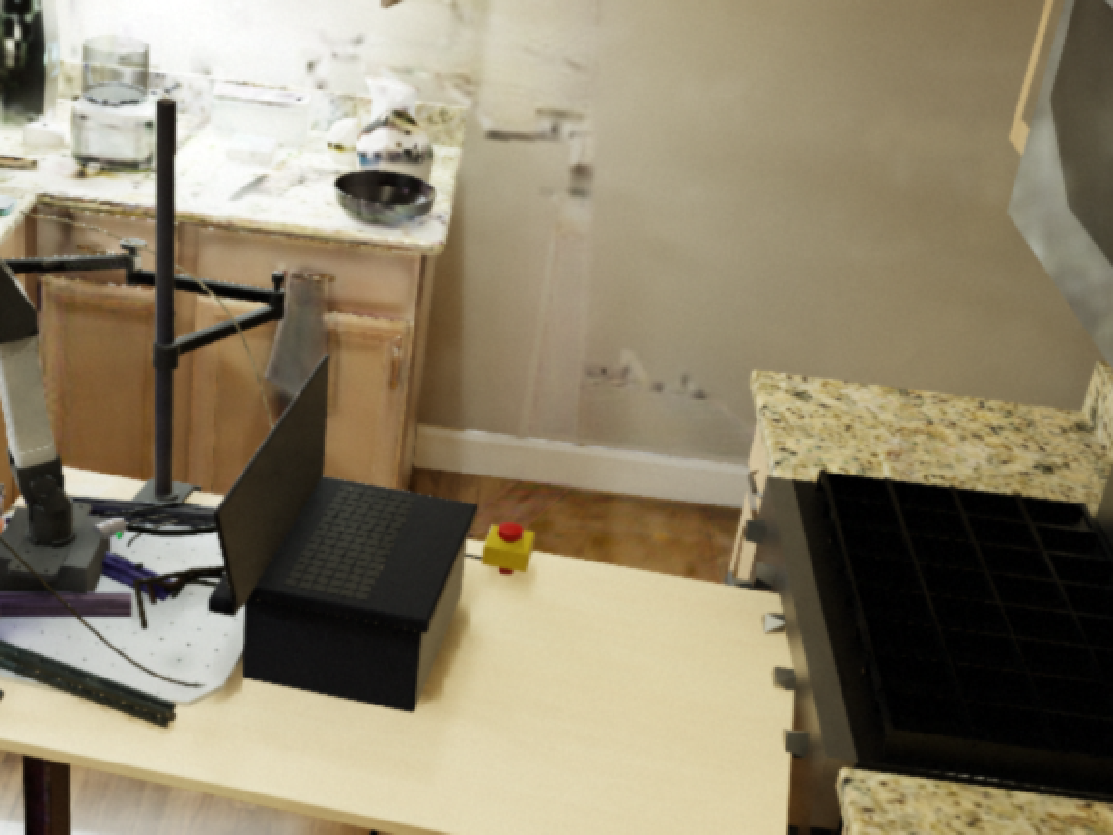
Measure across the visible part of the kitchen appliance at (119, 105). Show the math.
True size ≈ 31.9 cm
Edge pixels: (108, 171), (131, 36)
Size in pixels = √((131 − 108)² + (171 − 36)²) = 137 px
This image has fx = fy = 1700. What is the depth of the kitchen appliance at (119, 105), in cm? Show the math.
Depth = focal length × true size ÷ size in pixels = 1700 × 31.9 ÷ 137 = 395.8 cm
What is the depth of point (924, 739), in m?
2.148
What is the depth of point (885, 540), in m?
2.610
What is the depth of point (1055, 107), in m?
2.405
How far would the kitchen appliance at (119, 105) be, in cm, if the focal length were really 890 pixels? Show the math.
Depth = focal length × true size ÷ size in pixels = 890 × 31.9 ÷ 137 = 207.2 cm
